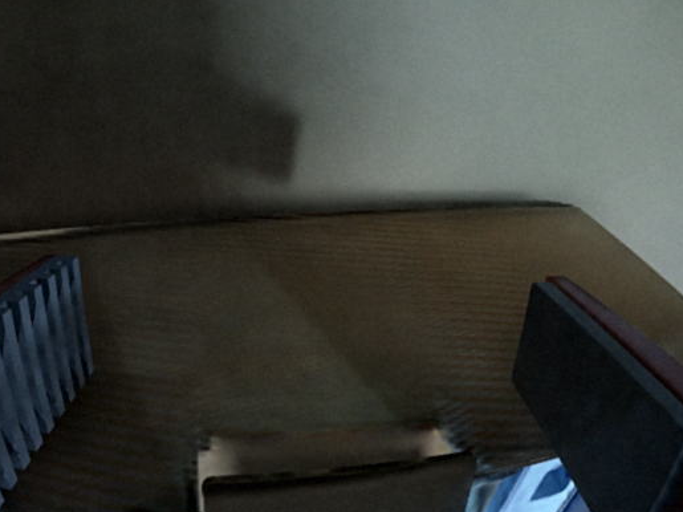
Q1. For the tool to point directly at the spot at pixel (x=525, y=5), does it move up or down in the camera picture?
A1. up

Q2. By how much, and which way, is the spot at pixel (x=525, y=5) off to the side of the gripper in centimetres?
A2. right 6.2

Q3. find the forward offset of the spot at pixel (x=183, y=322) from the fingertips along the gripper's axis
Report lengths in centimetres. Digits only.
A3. 2.2

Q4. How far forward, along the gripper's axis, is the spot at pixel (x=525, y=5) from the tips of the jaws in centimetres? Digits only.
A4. 7.1

